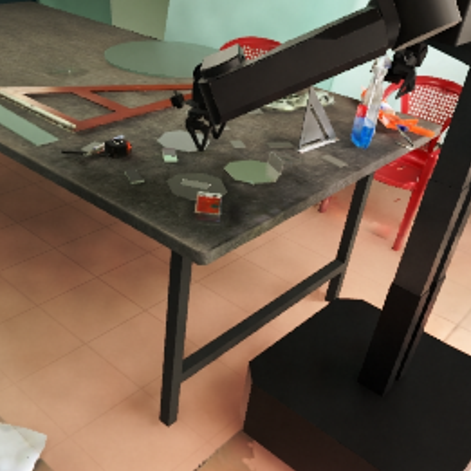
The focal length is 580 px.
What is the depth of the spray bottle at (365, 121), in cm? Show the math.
Actual size ≈ 20.8 cm
Opposite edges: (359, 147), (377, 74)
Apparent size = sqrt((377 - 359)^2 + (147 - 74)^2) = 75 px
Depth = focal length * actual size / apparent size = 580 * 20.8 / 75 = 160.9 cm
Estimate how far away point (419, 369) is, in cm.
171.6
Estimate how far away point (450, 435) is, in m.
1.513
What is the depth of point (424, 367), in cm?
172.3
